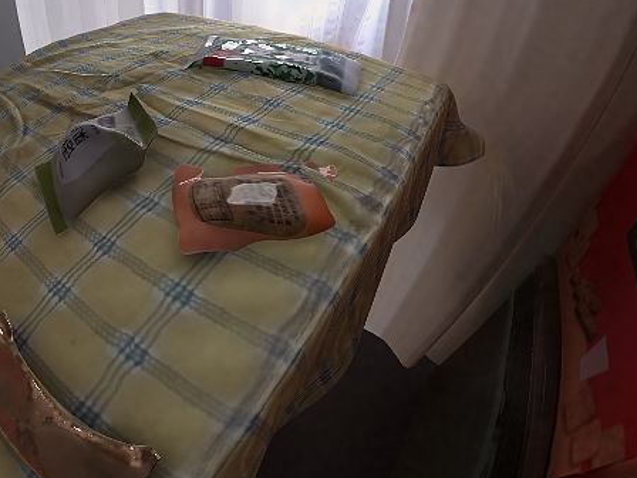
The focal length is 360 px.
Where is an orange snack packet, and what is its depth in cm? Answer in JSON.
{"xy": [249, 211], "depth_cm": 14.8}
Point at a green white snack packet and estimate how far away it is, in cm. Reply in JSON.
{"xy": [76, 160], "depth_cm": 15.4}
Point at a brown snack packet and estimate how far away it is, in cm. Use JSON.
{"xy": [68, 454], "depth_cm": 7.2}
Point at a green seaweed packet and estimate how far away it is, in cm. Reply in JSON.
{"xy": [340, 76], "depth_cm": 26.8}
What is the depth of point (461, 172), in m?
0.441
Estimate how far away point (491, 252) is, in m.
0.449
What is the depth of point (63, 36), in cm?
119.6
